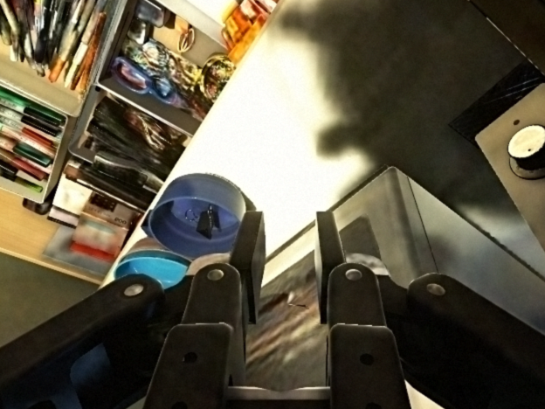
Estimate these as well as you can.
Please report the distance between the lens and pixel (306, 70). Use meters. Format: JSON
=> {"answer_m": 0.313}
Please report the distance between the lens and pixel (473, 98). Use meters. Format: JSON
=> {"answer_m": 0.318}
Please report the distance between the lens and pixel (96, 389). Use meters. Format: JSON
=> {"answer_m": 0.087}
